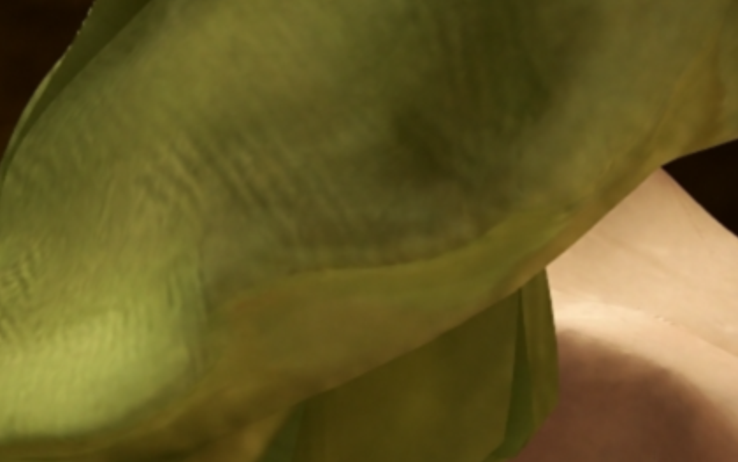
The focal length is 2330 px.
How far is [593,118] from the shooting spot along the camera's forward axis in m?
0.220

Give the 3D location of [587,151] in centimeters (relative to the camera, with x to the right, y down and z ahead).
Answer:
(2.1, -0.8, 22.1)

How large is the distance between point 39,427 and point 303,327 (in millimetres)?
29

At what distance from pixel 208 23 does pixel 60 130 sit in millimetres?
24

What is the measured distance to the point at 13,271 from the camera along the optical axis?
256mm

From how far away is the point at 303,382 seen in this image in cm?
25.2

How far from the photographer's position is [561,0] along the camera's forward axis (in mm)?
223

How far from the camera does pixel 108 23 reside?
10.36 inches

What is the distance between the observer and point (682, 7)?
223 millimetres

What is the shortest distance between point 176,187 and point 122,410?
0.024 metres

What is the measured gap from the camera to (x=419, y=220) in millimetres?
227

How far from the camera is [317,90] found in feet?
0.772

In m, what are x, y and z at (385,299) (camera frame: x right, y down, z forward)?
(0.002, 0.007, 0.238)

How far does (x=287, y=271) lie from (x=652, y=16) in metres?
0.044

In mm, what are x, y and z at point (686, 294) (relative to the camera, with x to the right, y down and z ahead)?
(56, 11, 413)

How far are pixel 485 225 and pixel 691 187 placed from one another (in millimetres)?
296

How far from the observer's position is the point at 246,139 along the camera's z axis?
0.766 feet
